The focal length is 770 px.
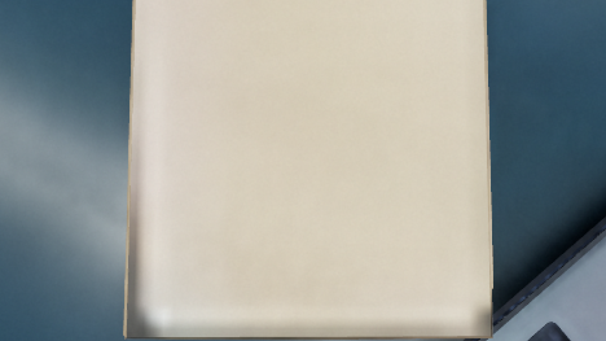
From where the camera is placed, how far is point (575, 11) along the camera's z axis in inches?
9.72

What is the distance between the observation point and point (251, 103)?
0.13m

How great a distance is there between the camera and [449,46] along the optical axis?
0.428 ft

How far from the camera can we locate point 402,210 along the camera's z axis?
0.422 ft

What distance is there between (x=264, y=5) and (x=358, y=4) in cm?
1.6

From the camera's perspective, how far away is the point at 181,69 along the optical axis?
0.431 feet

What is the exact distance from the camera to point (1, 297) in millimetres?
245

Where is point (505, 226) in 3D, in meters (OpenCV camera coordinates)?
(0.064, 0.018, 0.243)

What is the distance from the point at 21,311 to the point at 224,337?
139 millimetres

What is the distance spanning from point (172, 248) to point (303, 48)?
0.04 meters

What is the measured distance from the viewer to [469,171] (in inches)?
5.07

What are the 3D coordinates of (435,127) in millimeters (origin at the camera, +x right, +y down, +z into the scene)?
(22, -7, 129)

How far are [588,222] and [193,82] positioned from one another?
158 mm

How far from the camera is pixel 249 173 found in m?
0.13

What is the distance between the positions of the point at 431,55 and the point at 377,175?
23 mm

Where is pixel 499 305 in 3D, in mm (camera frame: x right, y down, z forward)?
(61, 42, 241)

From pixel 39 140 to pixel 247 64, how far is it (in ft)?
0.46

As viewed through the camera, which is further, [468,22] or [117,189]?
[117,189]

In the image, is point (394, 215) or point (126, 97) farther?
point (126, 97)

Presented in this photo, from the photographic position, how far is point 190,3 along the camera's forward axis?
0.433 ft

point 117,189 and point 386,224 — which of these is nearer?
point 386,224
